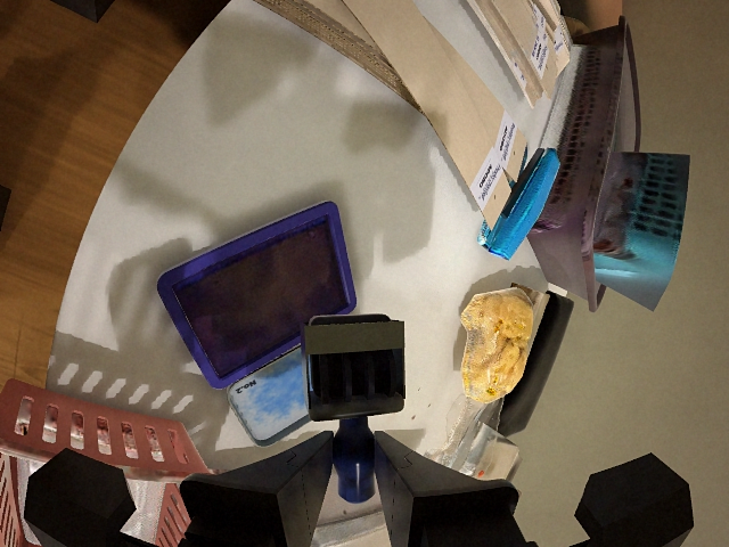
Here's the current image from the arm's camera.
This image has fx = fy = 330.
Measured from the camera, the stamp at <350, 394> is 123 millimetres away.
In the comparison between pixel <362, 433> and pixel <301, 409>, the closer to the camera is pixel <362, 433>.
The estimated depth of the fanned card strips at <538, 56> from the camera is 238 millimetres.
In the depth comparison of the long beige strip at <402, 26> and pixel <361, 509>, the closer one is the long beige strip at <402, 26>.
